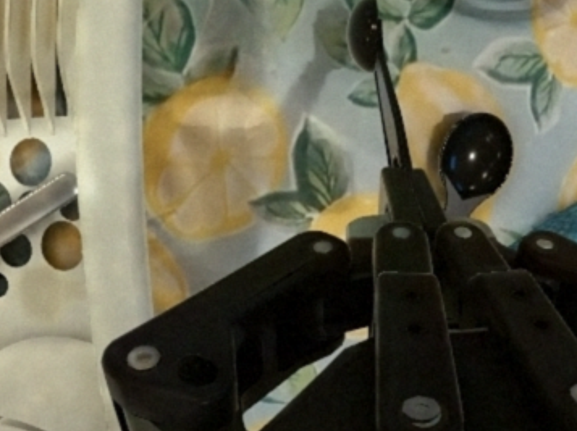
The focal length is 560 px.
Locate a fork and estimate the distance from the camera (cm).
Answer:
(67, 188), 26.1 cm

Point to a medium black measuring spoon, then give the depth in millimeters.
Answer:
(366, 37), 223 millimeters

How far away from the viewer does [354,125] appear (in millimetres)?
285

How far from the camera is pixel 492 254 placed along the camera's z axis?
0.12 m

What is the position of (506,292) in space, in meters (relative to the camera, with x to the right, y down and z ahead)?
(0.039, 0.015, 0.097)

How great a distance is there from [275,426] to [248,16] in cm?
23.4

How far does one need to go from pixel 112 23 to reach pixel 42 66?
0.314 feet

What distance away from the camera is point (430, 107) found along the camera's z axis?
28.8cm

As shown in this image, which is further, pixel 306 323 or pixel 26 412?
pixel 26 412

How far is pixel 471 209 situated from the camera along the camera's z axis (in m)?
0.28

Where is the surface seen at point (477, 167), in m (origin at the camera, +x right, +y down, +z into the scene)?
(0.102, -0.025, 0.291)

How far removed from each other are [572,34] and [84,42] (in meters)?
0.27

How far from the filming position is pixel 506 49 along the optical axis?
0.951 feet

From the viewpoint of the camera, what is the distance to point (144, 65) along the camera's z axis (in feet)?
0.88

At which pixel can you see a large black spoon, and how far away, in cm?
(475,144), 28.9 cm

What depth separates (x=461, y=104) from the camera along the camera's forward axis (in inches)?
11.42

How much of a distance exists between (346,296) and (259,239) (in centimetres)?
16.7

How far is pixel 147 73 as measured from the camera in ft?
0.89
